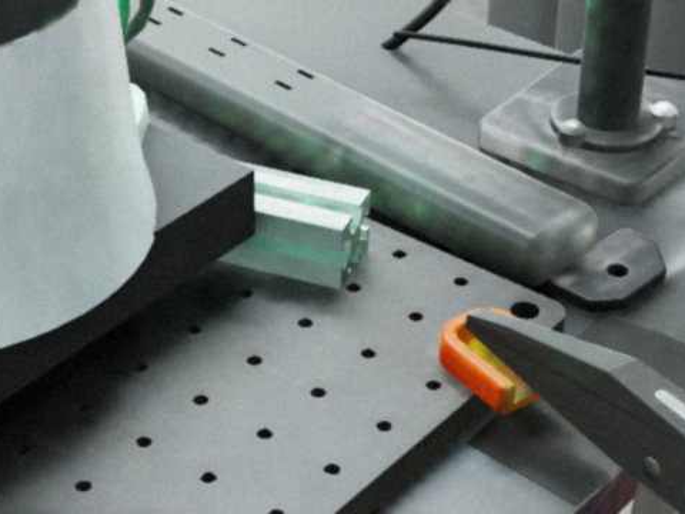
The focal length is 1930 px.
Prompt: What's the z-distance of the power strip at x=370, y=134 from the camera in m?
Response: 0.699

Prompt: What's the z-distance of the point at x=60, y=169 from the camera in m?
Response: 0.535

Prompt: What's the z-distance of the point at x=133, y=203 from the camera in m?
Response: 0.572

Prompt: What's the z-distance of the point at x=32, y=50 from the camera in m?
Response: 0.514

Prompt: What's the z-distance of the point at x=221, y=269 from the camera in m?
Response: 0.643

